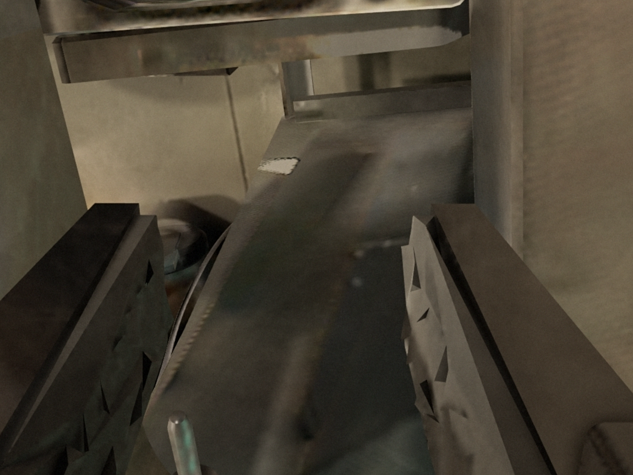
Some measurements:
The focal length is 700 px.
Operator: Give me the range from the camera to the point at (1, 311). No need to be exact.
Robot: 5 cm.
Operator: Estimate the distance between the camera and the point at (66, 298). No need to be exact.
Robot: 5 cm.
Operator: From the camera, how far is the point at (181, 435)? No need to be exact.
Robot: 13 cm.
Operator: what is distance of the point at (480, 245) to the camera
No need to be exact.
Robot: 6 cm.
Operator: The point at (184, 469) — depth? No need to be exact.
Robot: 14 cm.
Operator: Compute the depth of the point at (112, 206) in camera coordinates. No need to be exact.
Robot: 7 cm.
Operator: From where this photo was taken, how far away is the point at (441, 238)? No need to be exact.
Robot: 6 cm.
Operator: The point at (66, 298) from the point at (184, 469), distance? No need to be exact.
Robot: 10 cm.
